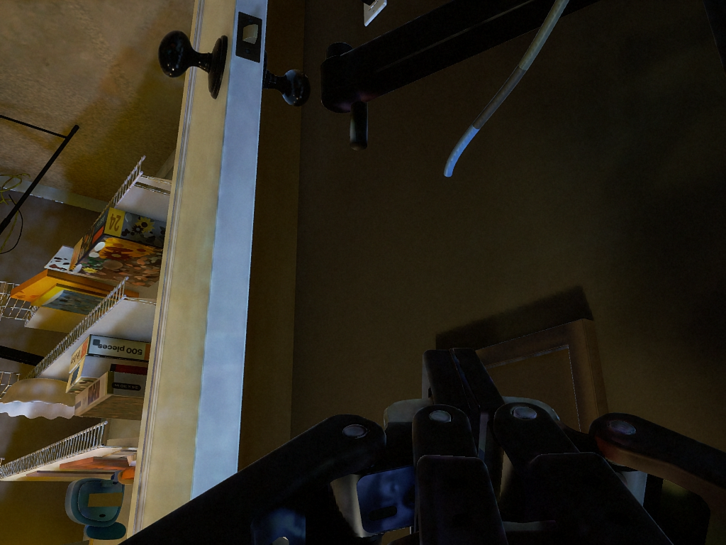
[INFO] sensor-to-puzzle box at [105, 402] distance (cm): 142.0
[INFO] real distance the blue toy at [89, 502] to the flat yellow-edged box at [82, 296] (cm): 67.4
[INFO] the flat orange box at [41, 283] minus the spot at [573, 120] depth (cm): 109.6
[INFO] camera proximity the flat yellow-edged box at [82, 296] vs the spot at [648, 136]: spot at [648, 136]
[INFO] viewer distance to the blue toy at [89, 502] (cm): 154.8
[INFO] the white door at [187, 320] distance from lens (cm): 70.1
